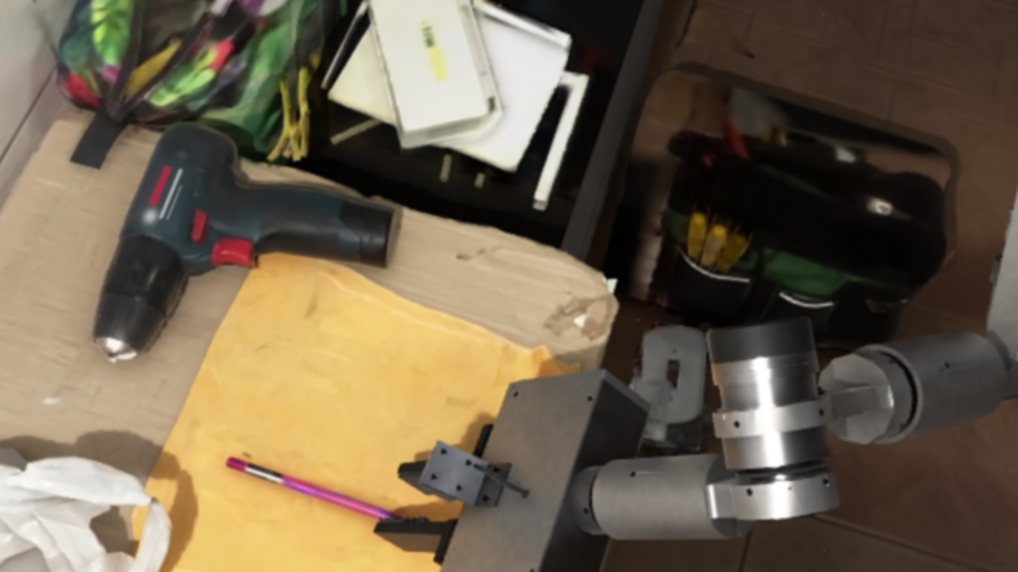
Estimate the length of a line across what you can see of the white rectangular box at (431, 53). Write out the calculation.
Physical size ≈ 7.6 cm
Endpoints: (387, 65), (468, 43)
Size in the image = √((468 - 387)² + (65 - 43)²) = 84 px
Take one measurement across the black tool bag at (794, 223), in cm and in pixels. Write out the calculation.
Physical size ≈ 41.4 cm
Endpoints: (624, 172), (942, 268)
Size in the image = √((942 - 624)² + (268 - 172)²) = 332 px
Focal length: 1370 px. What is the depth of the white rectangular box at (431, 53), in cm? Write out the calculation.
Depth = focal length × physical size / size in the image = 1370 × 7.6 / 84 = 124.0 cm
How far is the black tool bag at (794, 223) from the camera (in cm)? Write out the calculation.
Depth = focal length × physical size / size in the image = 1370 × 41.4 / 332 = 170.8 cm
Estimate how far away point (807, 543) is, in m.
1.793
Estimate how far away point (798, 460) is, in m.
0.637
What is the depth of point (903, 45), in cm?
220.0
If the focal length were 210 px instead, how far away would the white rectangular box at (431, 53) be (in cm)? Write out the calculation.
Depth = focal length × physical size / size in the image = 210 × 7.6 / 84 = 19.0 cm
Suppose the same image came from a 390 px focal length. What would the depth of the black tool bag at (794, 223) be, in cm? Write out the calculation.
Depth = focal length × physical size / size in the image = 390 × 41.4 / 332 = 48.6 cm
